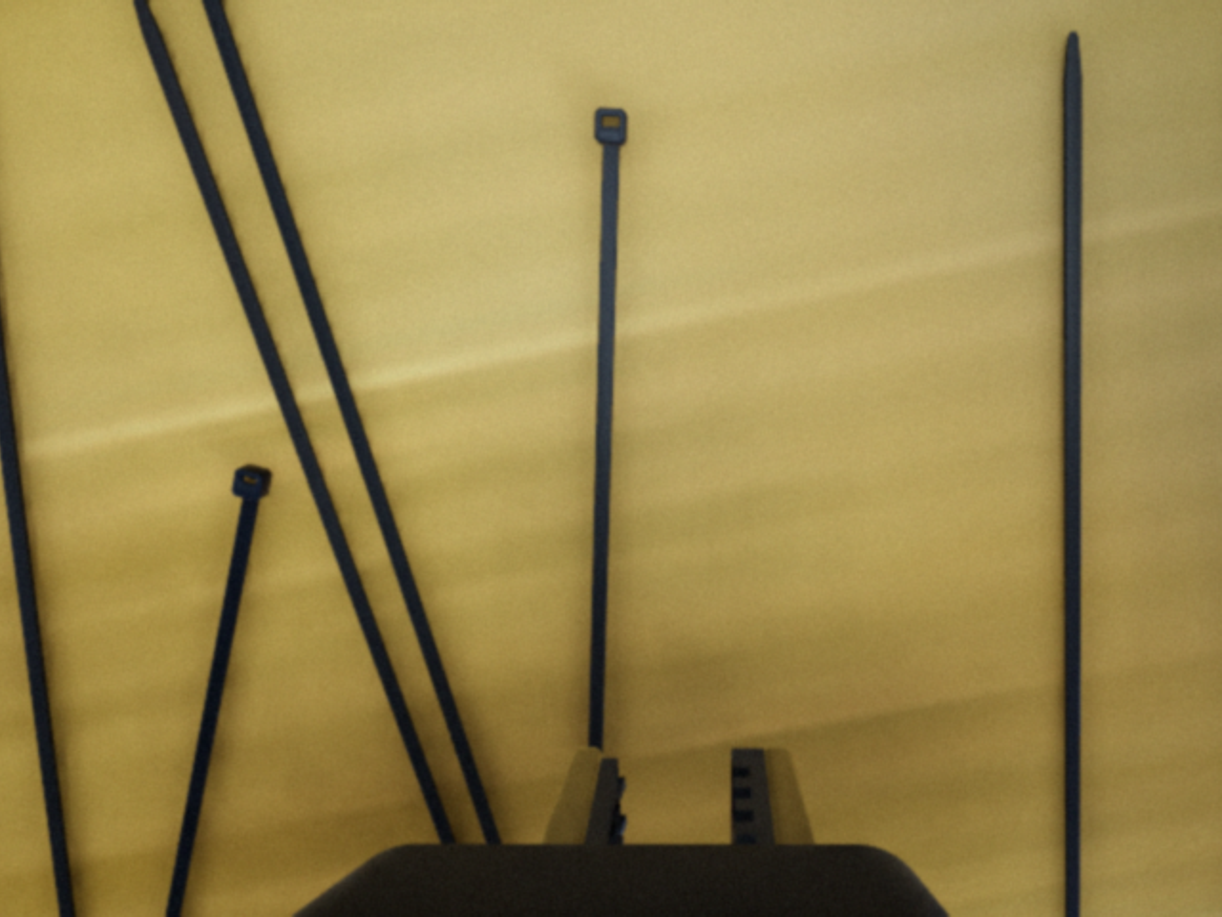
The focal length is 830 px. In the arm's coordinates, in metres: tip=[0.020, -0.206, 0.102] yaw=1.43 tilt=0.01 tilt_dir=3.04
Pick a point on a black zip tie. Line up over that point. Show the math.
Black zip tie: at (611, 140)
Spot straight below the gripper: (689, 643)
Gap right in the picture ≈ -0.013 m
Gap up in the picture ≈ 0.090 m
Picture right, in the arm's axes = (cos(yaw), sin(yaw)) = (cos(1.43), sin(1.43)) = (0.140, 0.990)
Picture up, in the arm's axes = (-sin(yaw), cos(yaw)) = (-0.990, 0.140)
Move = gap right · picture right + gap up · picture up = -0.013 · (0.140, 0.990) + 0.090 · (-0.990, 0.140) = (-0.091, 0.000) m
Target = tip + move = (0.020, -0.206) + (-0.091, 0.000) = (-0.071, -0.206) m
Distance to move = √((-0.091)² + 0.000²) = 0.091 m
Lined up already (within 0.02 m)? 0.091 ≥ 0.02, so no
